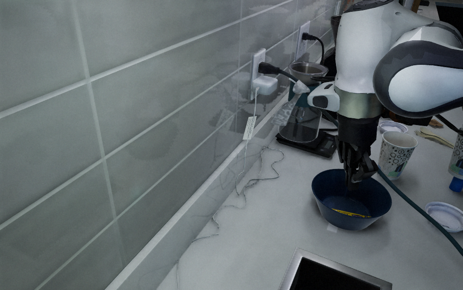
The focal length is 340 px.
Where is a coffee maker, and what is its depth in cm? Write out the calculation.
Pixel: (310, 67)
Edges: (289, 65), (327, 70)
Size in the image = sqrt((327 - 289)**2 + (70 - 65)**2) = 38 px
Physical size ~ 10.8 cm
Depth = focal length * physical size / size in the image = 340 * 10.8 / 38 = 96.6 cm
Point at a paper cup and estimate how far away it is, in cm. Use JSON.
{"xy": [396, 158], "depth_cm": 87.6}
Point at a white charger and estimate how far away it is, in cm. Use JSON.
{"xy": [268, 82], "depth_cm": 81.0}
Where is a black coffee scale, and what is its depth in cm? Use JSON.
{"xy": [319, 144], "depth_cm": 104.1}
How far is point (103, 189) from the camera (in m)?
0.434
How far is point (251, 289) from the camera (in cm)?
61.7
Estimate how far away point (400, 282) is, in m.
0.641
